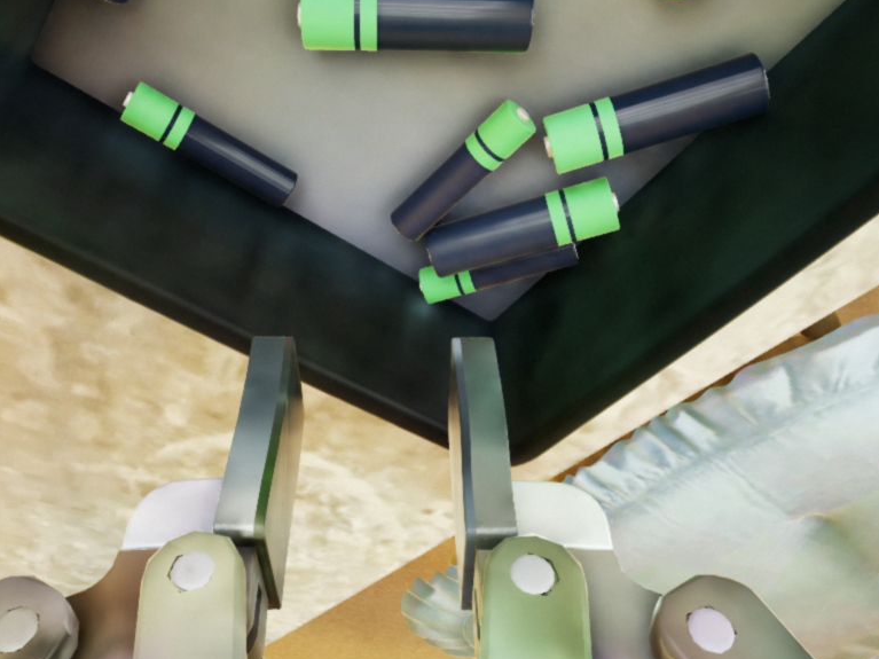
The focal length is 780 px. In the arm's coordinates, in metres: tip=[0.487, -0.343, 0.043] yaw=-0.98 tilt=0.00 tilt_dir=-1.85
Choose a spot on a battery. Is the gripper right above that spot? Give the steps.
Battery: at (444, 9)
Where the gripper would land: (384, 134)
Gap right in the picture ~ 0.014 m
Gap up in the picture ~ 0.037 m
Picture right, in the arm's axes = (cos(yaw), sin(yaw)) = (cos(-0.98), sin(-0.98)) = (0.557, -0.830)
Picture up, in the arm's axes = (-sin(yaw), cos(yaw)) = (0.830, 0.557)
Move = gap right * picture right + gap up * picture up = 0.014 * (0.557, -0.830) + 0.037 * (0.830, 0.557) = (0.039, 0.009) m
New position = tip + move = (0.487, -0.343) + (0.039, 0.009) = (0.526, -0.334) m
Distance to move = sqrt(0.039**2 + 0.009**2) = 0.040 m
Lined up (within 0.02 m)? 0.040 >= 0.02, so no
